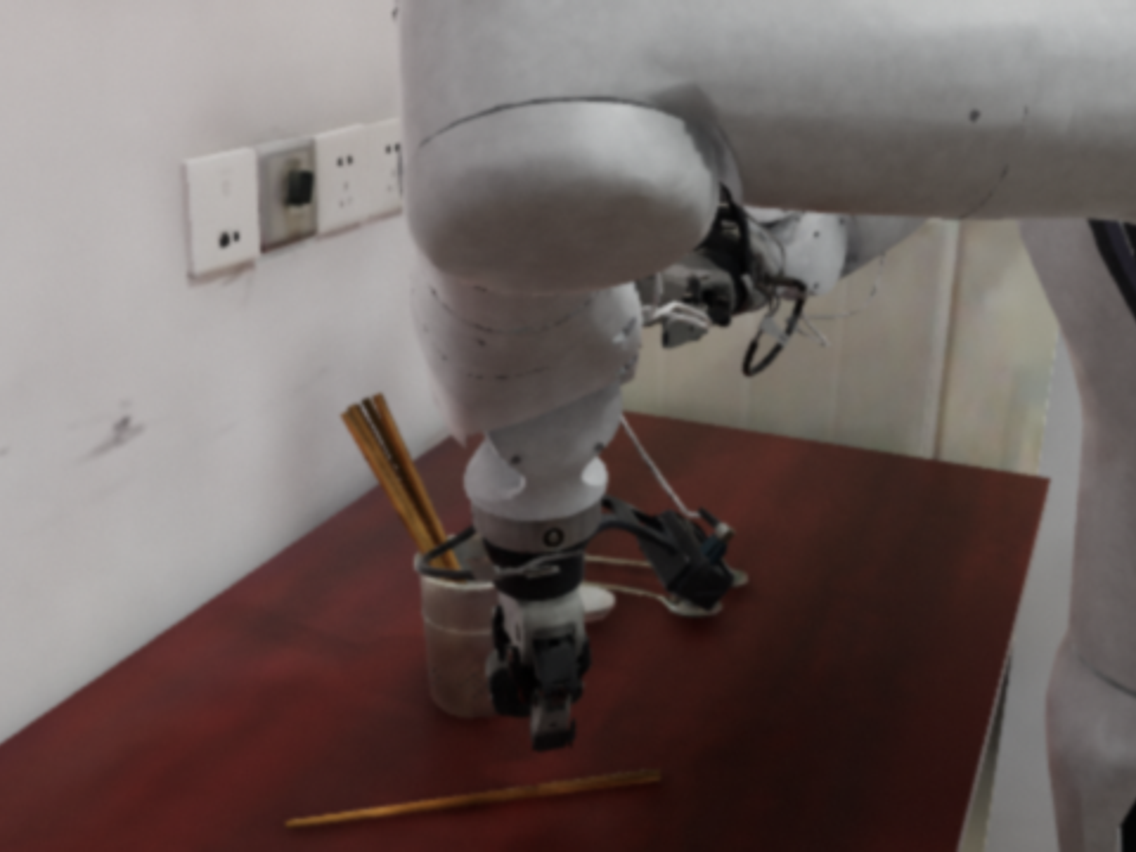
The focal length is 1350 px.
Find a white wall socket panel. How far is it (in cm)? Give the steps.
Location: (325, 178)
Edges: (339, 128), (343, 226)
Size in the image = √((343 - 339)² + (226 - 128)²) = 98 px
Actual size ≈ 8.8 cm
Distance = focal length · actual size / size in the image = 1350 · 8.8 / 98 = 121.2 cm
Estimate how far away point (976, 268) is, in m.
1.402
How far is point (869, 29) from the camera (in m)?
0.401
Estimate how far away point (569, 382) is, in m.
0.630
